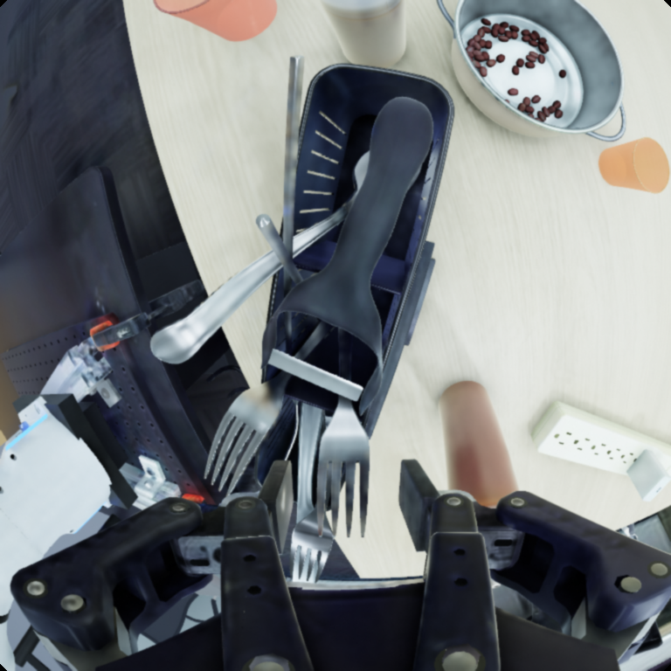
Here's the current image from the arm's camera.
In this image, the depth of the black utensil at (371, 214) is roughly 11.2 centimeters.
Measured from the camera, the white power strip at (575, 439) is 24.3 centimeters away.
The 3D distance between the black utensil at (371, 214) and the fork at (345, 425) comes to 10.3 centimeters.
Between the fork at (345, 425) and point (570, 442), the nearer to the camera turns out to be the fork at (345, 425).
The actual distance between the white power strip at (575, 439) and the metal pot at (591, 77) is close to 31.7 centimeters.
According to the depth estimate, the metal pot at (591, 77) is 13.0 centimeters from the camera.
